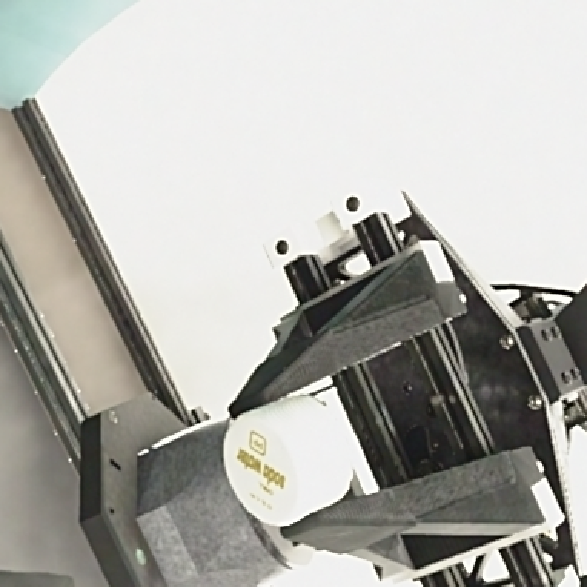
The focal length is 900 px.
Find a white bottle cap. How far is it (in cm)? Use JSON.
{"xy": [309, 454], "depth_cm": 22.0}
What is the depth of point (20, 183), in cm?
75.5
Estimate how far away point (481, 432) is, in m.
0.286
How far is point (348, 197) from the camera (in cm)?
29.0
